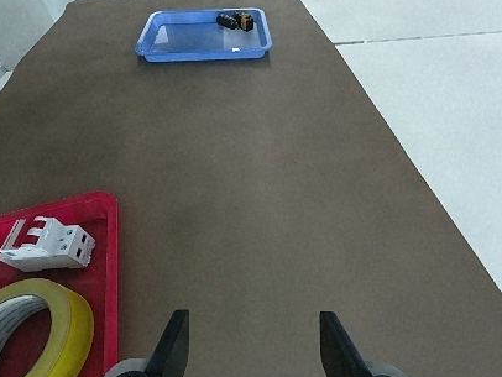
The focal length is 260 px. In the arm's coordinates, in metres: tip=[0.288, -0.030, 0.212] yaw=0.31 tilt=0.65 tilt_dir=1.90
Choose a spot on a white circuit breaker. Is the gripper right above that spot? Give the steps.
White circuit breaker: pixel (50, 235)
Where the gripper would land: (252, 356)
Error right in the image ≈ -0.224 m
Error up in the image ≈ 0.103 m
Image right, in the arm's axes = (cos(yaw), sin(yaw)) = (cos(0.31), sin(0.31)) = (0.952, 0.305)
Image up, in the arm's axes = (-sin(yaw), cos(yaw)) = (-0.305, 0.952)
Move = error right × image right + error up × image up = -0.224 × (0.952, 0.305) + 0.103 × (-0.305, 0.952) = (-0.245, 0.030) m
Target = tip + move = (0.288, -0.030) + (-0.245, 0.030) = (0.043, 0.000) m
Distance to move = √((-0.245)² + 0.030²) = 0.247 m
Lined up (within 0.02 m)? 0.247 ≥ 0.02, so no
